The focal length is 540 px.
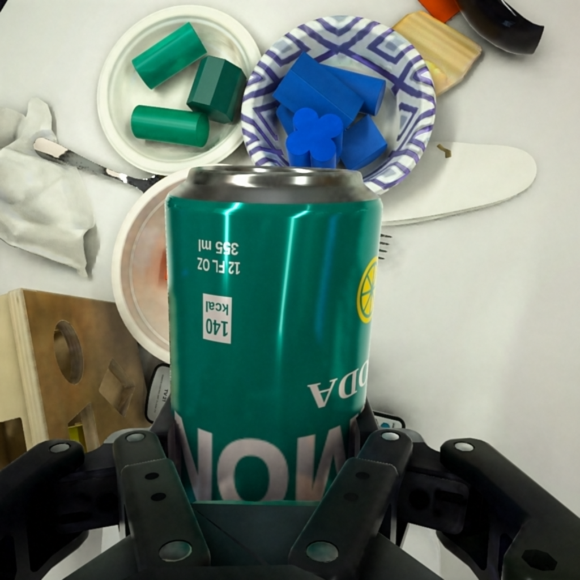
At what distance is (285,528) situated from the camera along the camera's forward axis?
11.1 centimetres

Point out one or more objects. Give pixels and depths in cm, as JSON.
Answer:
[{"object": "green cylinder", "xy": [184, 51], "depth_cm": 45.7}, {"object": "green block", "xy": [225, 81], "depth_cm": 43.7}, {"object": "blue block", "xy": [354, 154], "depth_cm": 42.9}]

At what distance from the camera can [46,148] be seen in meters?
0.495

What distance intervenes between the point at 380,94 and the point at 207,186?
0.325m

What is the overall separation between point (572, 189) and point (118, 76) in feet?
1.285

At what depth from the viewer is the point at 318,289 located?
14.1 cm

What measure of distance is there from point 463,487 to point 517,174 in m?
0.344

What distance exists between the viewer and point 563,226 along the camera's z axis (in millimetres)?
413

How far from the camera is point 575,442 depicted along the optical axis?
397 mm

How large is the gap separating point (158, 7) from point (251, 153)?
0.626 feet

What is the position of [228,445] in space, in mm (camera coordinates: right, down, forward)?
(-17, 43, 150)

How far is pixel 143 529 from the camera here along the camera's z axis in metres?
0.101

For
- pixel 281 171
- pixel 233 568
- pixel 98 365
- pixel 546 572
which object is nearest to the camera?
pixel 233 568

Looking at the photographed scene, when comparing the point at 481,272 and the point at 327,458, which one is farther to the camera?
the point at 481,272

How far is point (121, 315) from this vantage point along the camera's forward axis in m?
0.408

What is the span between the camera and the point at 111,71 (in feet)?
1.571

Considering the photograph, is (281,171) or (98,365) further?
(98,365)

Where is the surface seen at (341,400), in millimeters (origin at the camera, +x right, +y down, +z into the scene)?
(15, 32, 156)
